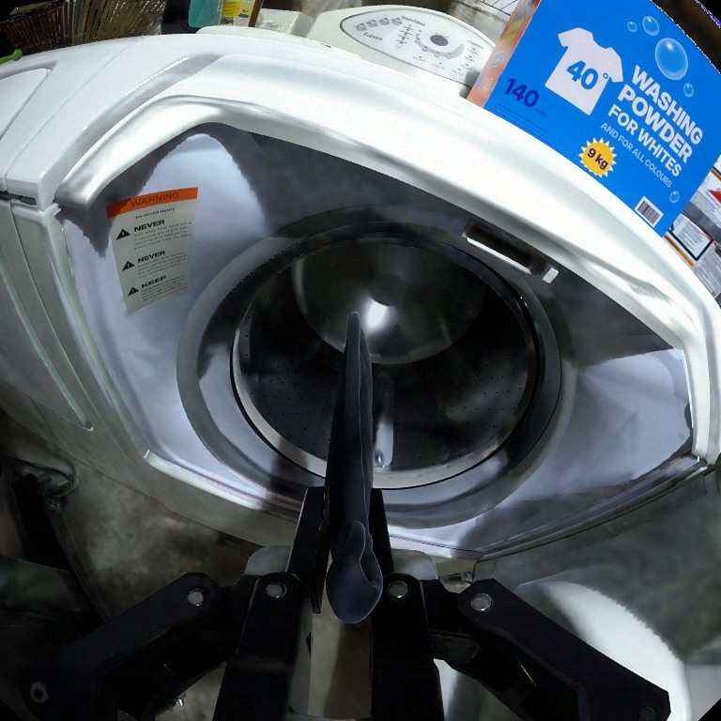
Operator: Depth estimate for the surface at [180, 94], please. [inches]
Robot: Somewhere near 6.3in.
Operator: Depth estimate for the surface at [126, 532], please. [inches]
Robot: Somewhere near 25.1in.
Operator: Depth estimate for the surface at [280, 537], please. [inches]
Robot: Somewhere near 23.1in.
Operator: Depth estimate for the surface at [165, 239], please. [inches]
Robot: Somewhere near 8.6in.
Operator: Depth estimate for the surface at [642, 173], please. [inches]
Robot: Somewhere near 9.9in.
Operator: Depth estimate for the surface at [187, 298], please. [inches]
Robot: Somewhere near 11.3in.
